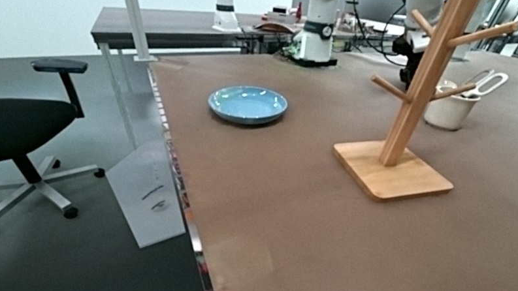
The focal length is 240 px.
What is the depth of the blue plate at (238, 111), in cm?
60.2
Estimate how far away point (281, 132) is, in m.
0.539
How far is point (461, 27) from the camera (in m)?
0.307
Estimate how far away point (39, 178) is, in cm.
123.4
